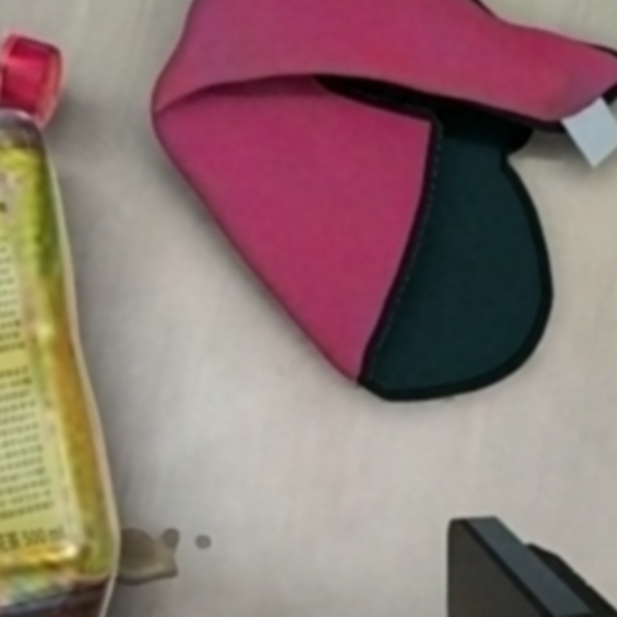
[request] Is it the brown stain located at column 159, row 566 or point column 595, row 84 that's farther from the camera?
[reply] Point column 595, row 84
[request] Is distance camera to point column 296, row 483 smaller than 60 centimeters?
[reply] Yes
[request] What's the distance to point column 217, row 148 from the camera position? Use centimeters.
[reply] 32.0 centimeters
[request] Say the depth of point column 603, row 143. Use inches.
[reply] 14.1 inches
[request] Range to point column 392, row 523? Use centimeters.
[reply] 32.9 centimeters
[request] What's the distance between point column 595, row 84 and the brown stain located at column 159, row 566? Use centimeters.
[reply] 25.2 centimeters
